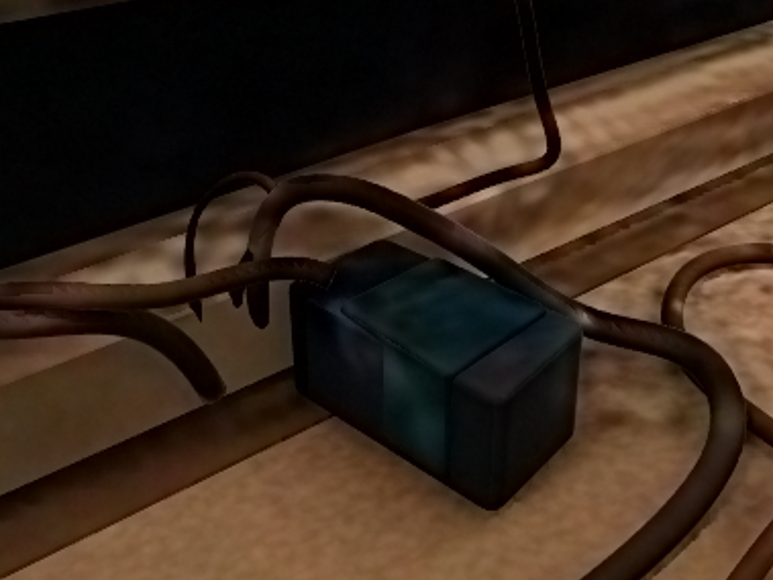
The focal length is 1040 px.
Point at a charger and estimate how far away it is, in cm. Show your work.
Position in the image: (374, 342)
Edges: (379, 443), (483, 278)
Apparent size = sqrt((483 - 379)**2 + (443 - 278)**2) = 195 px
Real size ~ 10.4 cm
Distance = focal length * real size / apparent size = 1040 * 10.4 / 195 = 55.5 cm
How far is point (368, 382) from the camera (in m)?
0.544
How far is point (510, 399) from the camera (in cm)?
48.8
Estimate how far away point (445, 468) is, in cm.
52.1
